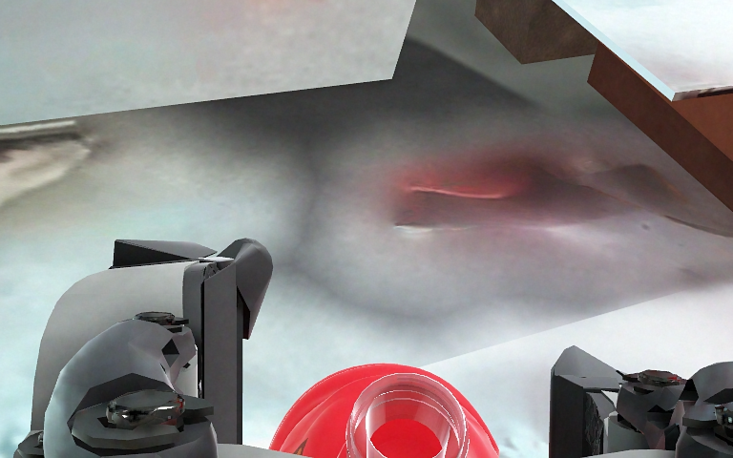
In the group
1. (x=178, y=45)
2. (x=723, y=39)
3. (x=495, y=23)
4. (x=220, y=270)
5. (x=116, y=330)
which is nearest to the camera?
(x=116, y=330)

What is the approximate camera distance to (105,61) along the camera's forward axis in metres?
0.446

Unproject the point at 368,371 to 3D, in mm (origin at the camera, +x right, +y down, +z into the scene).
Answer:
(1, 43, 170)

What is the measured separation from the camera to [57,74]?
0.446 meters

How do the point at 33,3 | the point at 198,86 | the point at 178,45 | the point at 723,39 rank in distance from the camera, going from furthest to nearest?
the point at 198,86 → the point at 178,45 → the point at 33,3 → the point at 723,39

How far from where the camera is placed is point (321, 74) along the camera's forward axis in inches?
19.68

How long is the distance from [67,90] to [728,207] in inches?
19.78

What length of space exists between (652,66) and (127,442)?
33.8 centimetres

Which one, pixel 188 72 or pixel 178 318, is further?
pixel 188 72

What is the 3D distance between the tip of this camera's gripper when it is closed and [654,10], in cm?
34.0

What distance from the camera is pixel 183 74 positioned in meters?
0.470

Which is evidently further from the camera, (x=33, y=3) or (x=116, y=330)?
(x=33, y=3)

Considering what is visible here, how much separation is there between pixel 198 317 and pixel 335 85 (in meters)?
0.455

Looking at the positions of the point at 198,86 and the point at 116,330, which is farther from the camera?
the point at 198,86

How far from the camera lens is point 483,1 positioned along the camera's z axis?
59.3 centimetres

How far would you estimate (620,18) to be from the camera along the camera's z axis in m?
0.352

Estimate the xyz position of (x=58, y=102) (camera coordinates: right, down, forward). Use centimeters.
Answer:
(-25.1, -10.3, 46.4)

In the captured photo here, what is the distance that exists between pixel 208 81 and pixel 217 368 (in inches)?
16.93

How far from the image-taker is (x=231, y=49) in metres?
0.462

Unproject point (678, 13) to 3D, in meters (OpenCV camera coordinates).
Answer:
(0.195, -0.135, 0.357)

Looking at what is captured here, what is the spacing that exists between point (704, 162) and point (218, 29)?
0.369m

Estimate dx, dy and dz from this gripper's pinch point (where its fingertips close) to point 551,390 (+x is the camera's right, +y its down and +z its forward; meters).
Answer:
(0.026, -0.005, -0.021)

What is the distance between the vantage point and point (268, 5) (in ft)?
1.447

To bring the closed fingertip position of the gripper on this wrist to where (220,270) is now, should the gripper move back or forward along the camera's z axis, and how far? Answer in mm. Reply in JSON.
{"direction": "back", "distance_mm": 32}

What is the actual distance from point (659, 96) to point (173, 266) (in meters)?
0.429

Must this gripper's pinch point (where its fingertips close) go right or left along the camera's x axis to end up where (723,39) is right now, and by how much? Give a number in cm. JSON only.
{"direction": "right", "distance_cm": 20.0}

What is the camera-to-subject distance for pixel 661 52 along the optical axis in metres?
0.319
